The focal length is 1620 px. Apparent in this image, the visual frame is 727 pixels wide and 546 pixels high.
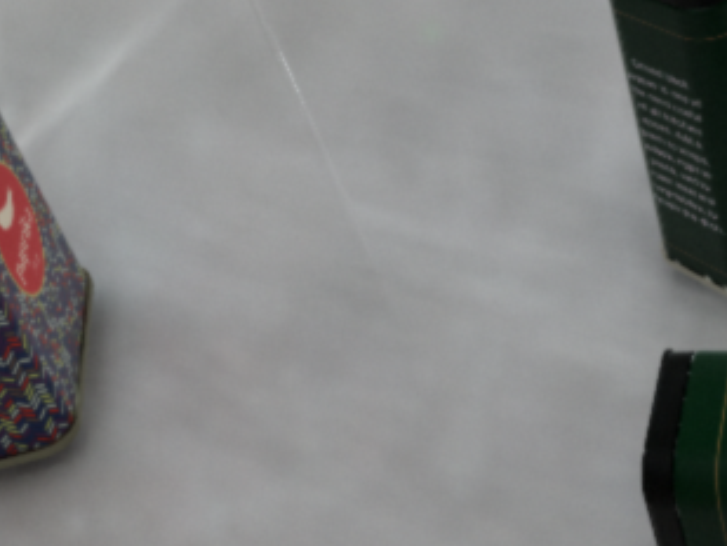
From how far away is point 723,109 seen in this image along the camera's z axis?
320 millimetres

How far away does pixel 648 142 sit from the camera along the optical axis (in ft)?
1.13

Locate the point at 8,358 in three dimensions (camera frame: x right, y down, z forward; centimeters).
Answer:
(-8.0, 1.9, 36.2)

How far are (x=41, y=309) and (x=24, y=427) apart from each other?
0.03 meters

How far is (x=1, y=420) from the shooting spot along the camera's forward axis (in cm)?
37.2

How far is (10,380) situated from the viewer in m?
0.36

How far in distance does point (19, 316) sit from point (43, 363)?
0.01 meters

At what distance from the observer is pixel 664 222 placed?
0.36 metres

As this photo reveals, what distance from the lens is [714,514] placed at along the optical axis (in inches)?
9.94

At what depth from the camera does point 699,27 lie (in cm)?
30.8

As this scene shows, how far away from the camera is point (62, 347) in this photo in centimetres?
38.9

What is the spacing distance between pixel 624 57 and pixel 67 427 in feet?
0.51

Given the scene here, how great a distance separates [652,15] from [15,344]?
15.7 centimetres

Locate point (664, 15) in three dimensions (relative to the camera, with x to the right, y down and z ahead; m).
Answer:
(0.058, -0.049, 0.313)

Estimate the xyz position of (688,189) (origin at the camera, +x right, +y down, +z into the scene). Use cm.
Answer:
(6.8, -1.8, 34.4)

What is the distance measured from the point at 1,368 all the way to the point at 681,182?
0.508 feet

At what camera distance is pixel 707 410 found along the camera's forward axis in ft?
0.84
